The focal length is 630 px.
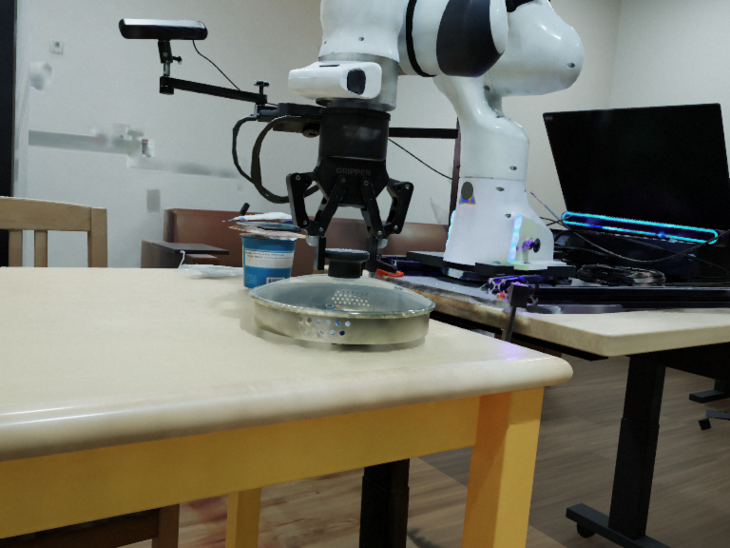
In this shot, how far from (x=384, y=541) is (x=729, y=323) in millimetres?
700

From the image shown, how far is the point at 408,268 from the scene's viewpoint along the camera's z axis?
1126mm

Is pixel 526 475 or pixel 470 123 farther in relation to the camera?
pixel 470 123

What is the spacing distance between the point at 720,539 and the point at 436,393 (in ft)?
5.94

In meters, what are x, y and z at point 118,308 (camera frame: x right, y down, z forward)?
(-0.291, 0.041, 0.746)

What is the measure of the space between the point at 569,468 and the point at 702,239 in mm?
1433

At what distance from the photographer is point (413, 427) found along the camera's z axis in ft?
2.07

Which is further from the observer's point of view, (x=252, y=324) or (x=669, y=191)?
(x=669, y=191)

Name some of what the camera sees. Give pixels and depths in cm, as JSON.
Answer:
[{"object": "clear plastic packet", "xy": [195, 272], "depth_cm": 105.0}, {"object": "glass lid", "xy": [285, 299], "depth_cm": 63.7}, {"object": "chair", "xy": [18, 220], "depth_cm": 126.7}]

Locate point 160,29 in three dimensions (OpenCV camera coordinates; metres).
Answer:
(-0.420, -0.500, 1.298)

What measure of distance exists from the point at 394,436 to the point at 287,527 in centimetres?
131.3

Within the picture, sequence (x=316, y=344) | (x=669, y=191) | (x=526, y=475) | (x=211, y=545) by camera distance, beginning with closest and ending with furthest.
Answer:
(x=316, y=344) < (x=526, y=475) < (x=669, y=191) < (x=211, y=545)

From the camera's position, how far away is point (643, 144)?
4.001 feet

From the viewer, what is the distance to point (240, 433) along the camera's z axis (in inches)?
20.72

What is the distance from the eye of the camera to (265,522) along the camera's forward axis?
1799mm

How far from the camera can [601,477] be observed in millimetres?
2306

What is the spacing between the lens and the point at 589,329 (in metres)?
0.77

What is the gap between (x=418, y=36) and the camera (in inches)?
27.23
